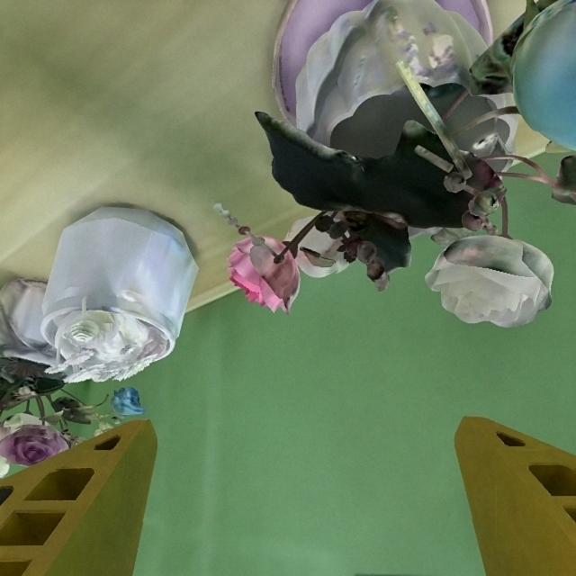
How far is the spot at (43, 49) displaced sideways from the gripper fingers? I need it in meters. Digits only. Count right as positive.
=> -0.134
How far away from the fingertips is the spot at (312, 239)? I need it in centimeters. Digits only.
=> 10.7
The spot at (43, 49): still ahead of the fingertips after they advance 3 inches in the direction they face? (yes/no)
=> Yes
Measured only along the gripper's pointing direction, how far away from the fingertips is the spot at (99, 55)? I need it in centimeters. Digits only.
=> 17.4
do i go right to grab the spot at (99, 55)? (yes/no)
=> No
